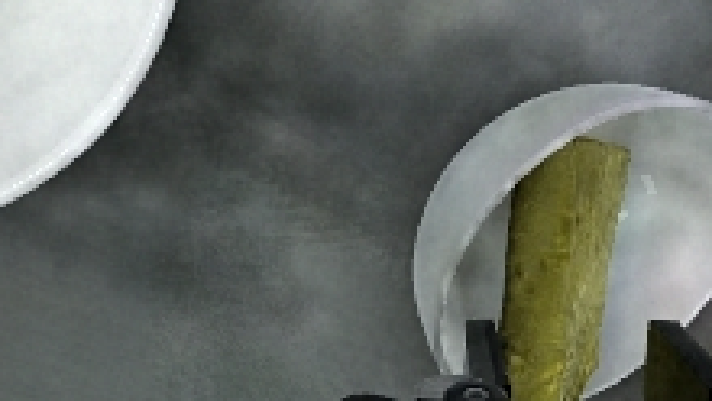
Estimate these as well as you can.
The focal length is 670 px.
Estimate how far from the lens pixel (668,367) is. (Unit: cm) About 14.3 cm.
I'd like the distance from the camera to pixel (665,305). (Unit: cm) About 23.8 cm.
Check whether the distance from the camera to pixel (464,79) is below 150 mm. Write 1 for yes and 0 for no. 0
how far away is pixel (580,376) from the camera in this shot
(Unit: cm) About 21.6 cm.
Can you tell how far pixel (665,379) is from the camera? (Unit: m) About 0.145 m.
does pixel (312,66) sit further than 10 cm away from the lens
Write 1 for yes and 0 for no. 1
